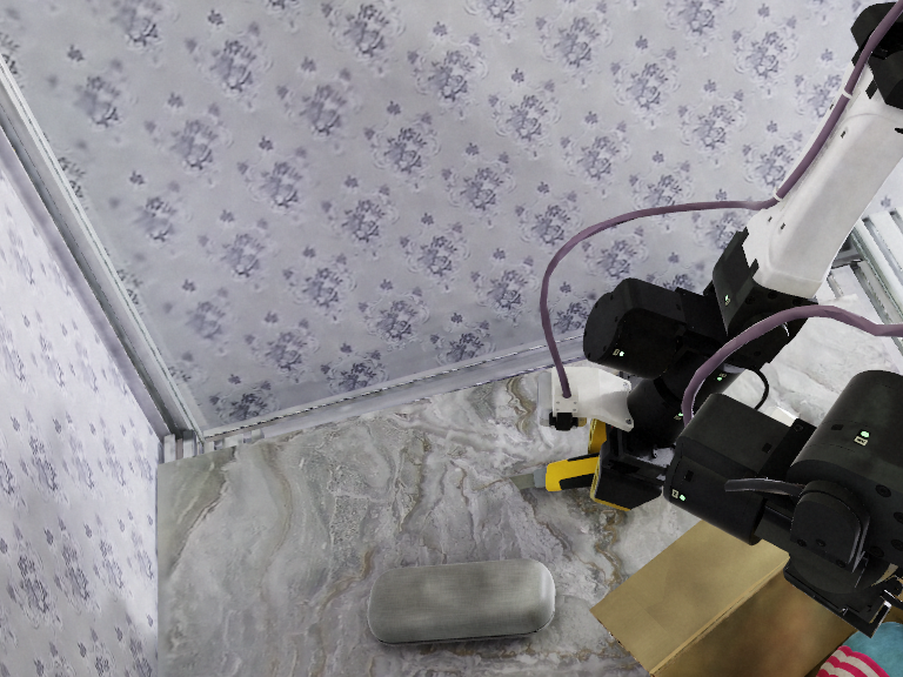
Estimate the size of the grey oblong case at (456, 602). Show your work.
Real span ≈ 15.5 cm
Endpoints: (368, 609), (554, 595)
Apparent span = √((554 - 368)² + (609 - 595)²) = 187 px
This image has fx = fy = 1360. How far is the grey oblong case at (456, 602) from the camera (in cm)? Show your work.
Distance from the camera = focal length · real span / apparent span = 1360 · 15.5 / 187 = 112.7 cm
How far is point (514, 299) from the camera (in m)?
1.397
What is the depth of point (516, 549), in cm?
118.8
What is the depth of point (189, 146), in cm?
119.4
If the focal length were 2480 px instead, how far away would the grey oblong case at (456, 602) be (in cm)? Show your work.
Distance from the camera = focal length · real span / apparent span = 2480 · 15.5 / 187 = 205.6 cm
